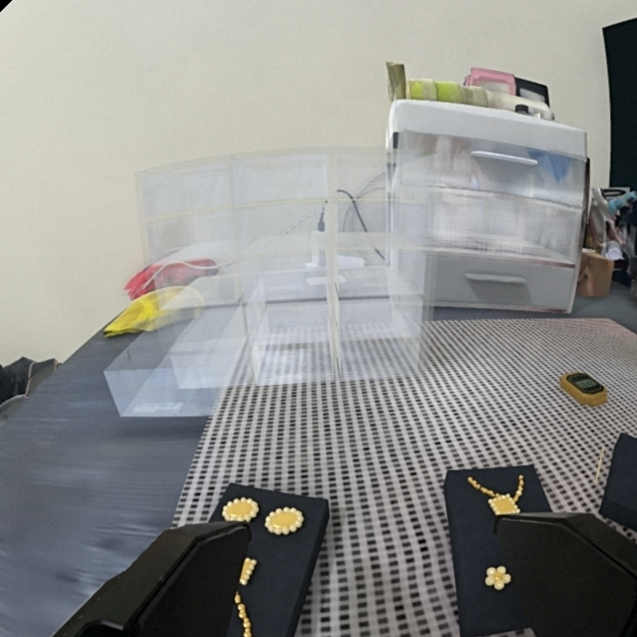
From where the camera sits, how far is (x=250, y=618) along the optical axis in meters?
0.076

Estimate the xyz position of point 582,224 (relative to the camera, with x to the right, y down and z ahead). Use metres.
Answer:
(0.308, -0.123, 0.309)

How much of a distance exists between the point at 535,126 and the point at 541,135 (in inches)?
0.45

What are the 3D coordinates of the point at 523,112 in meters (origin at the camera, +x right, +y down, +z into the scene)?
(0.226, -0.249, 0.293)

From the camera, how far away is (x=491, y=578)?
0.077 metres

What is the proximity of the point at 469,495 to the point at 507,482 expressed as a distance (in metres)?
0.020

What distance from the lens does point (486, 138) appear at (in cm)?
30.0

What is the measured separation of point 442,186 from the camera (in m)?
0.328

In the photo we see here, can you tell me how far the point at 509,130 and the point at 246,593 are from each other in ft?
1.411

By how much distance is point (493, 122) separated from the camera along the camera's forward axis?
0.292 meters

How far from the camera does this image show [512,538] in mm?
57

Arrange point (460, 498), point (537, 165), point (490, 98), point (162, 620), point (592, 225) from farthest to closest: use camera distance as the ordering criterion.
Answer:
point (592, 225) > point (490, 98) > point (537, 165) > point (460, 498) > point (162, 620)

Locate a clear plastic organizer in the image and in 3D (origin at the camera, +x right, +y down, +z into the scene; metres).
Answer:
[276, 235], at (-0.025, -0.048, 0.194)

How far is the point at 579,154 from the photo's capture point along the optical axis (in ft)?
0.919

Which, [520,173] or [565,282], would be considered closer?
[520,173]

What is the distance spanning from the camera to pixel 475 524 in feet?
0.336

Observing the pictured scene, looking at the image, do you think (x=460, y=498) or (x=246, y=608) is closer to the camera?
(x=246, y=608)

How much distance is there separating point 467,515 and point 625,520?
0.276ft
